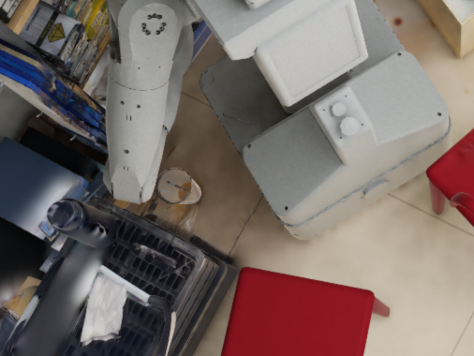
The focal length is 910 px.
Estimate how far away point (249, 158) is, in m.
2.193
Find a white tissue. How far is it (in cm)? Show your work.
Position in the image: (100, 313)
Edges: (88, 339), (126, 280)
Size in the image = sqrt((126 - 88)^2 + (339 - 280)^2) = 70 px
Real size: about 16.5 cm
Depth = focal length * real size / size in the image = 910 * 16.5 / 70 = 214.5 cm
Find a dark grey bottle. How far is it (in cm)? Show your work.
Position in the image: (96, 229)
Edges: (79, 241), (93, 207)
Size in the image = sqrt((93 - 79)^2 + (241 - 207)^2) = 37 px
Real size: about 8.6 cm
Depth = focal length * real size / size in the image = 910 * 8.6 / 37 = 211.5 cm
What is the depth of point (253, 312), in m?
2.130
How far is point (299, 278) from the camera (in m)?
2.134
